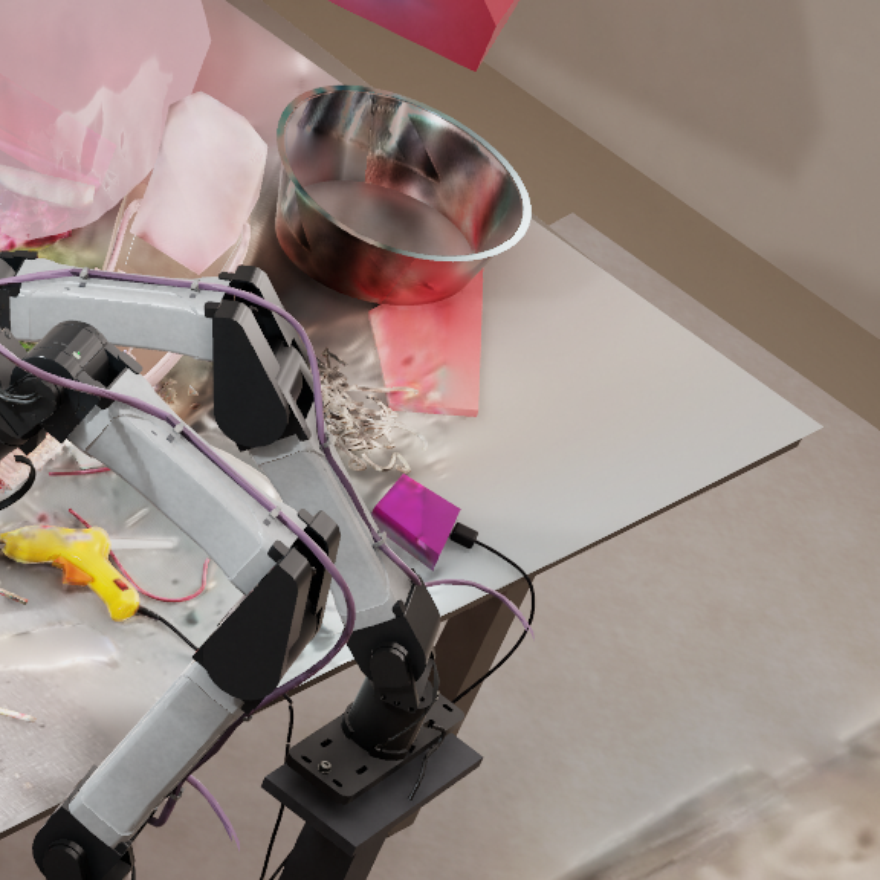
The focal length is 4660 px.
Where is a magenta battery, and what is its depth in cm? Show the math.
Position in the image: (422, 515)
Opposite edges: (382, 499), (447, 540)
Size in pixels = sqrt((447 - 382)**2 + (540 - 499)**2) = 77 px
True size ~ 7.4 cm
Depth = focal length * true size / size in pixels = 4660 * 7.4 / 77 = 447.8 cm
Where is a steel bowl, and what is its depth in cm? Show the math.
Position in the image: (379, 185)
Opposite edges: (278, 193), (528, 198)
Size in pixels = sqrt((528 - 278)**2 + (198 - 193)**2) = 250 px
True size ~ 26.9 cm
Depth = focal length * true size / size in pixels = 4660 * 26.9 / 250 = 501.4 cm
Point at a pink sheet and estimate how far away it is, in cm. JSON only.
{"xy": [410, 350], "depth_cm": 465.6}
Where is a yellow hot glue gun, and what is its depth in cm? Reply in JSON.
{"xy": [17, 544], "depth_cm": 416.0}
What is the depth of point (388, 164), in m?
4.89
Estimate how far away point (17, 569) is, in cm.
416.8
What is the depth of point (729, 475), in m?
4.73
